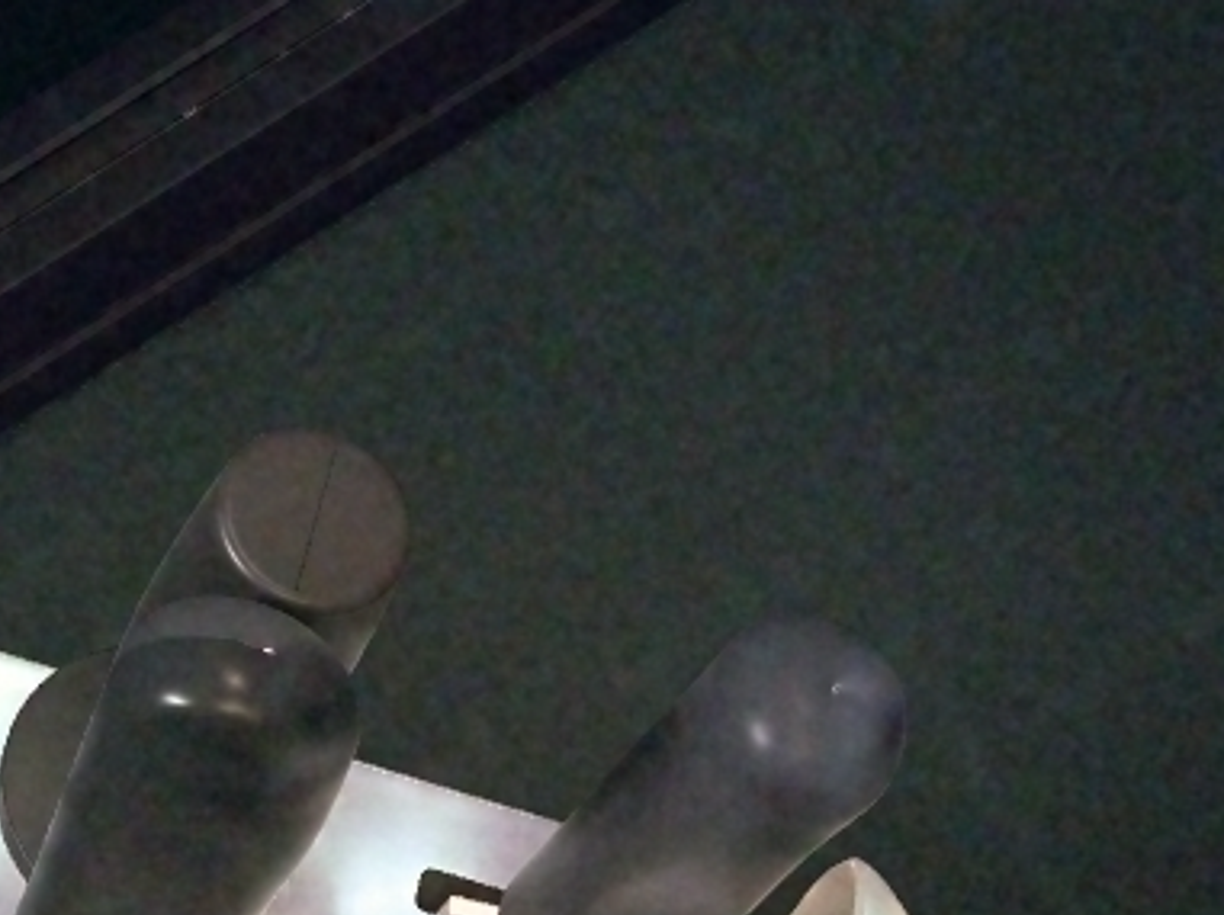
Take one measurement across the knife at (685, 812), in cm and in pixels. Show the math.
Actual size ≈ 1.4 cm
Endpoints: (629, 751), (764, 898)
Apparent size = √((764 - 629)² + (898 - 751)²) = 200 px
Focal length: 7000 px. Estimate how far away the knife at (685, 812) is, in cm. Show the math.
Distance from the camera = focal length × actual size / apparent size = 7000 × 1.4 / 200 = 49.0 cm
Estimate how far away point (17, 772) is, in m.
0.528
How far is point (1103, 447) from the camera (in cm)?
67.6
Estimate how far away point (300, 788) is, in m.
0.477
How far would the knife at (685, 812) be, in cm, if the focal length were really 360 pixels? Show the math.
Distance from the camera = focal length × actual size / apparent size = 360 × 1.4 / 200 = 2.5 cm
